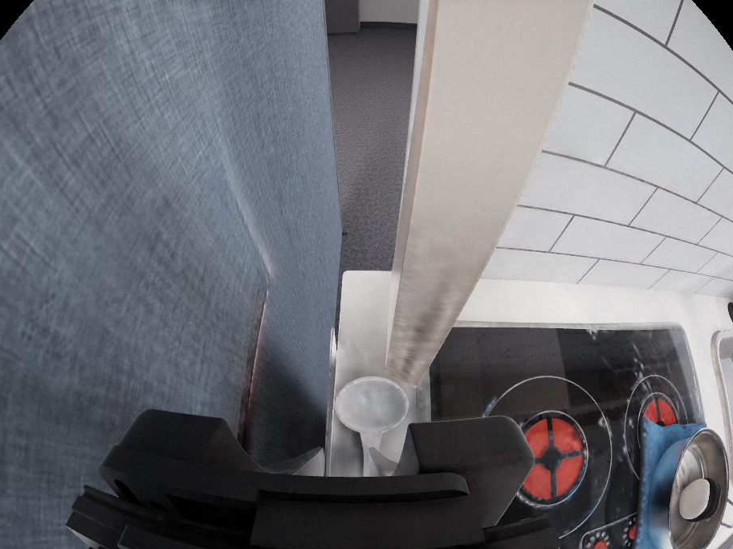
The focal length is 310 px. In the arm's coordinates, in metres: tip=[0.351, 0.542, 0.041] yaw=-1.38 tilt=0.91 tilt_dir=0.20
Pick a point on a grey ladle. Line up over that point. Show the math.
Grey ladle: pixel (376, 408)
Where the gripper would land: (347, 453)
Offset right in the image ≈ 0.016 m
Offset up in the image ≈ 0.025 m
Image right, in the arm's axes = (cos(yaw), sin(yaw)) = (cos(-1.38), sin(-1.38)) = (0.190, -0.982)
Image up, in the arm's axes = (-sin(yaw), cos(yaw)) = (0.982, 0.190)
Move = offset right × image right + offset up × image up = 0.016 × (0.190, -0.982) + 0.025 × (0.982, 0.190) = (0.028, -0.011) m
New position = tip + move = (0.351, 0.542) + (0.028, -0.011) = (0.379, 0.531) m
Length of the move = √(0.028² + (-0.011)²) = 0.030 m
Lined up to begin with (within 0.02 m)? 0.030 ≥ 0.02, so no
